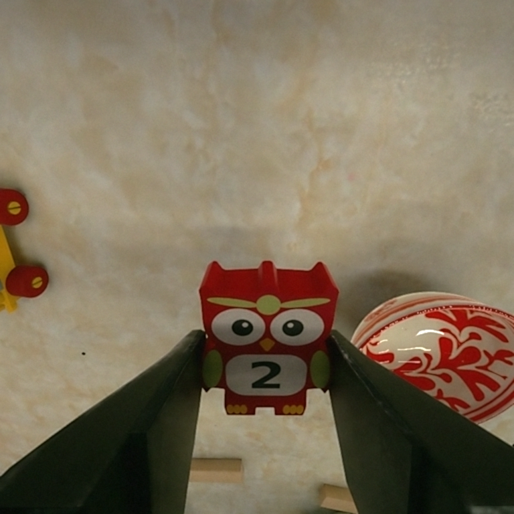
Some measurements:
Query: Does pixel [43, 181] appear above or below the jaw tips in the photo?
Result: In the photo, pixel [43, 181] is above the jaw tips.
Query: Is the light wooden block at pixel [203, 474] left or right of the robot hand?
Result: Easy: left.
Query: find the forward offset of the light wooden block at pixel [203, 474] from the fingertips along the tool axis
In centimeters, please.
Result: Roughly 17.5 cm.
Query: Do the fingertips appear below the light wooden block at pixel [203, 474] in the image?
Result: No.
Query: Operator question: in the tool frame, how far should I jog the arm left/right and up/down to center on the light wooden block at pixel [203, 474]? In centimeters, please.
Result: The gripper should go 7.1 cm left and 24.6 cm down.
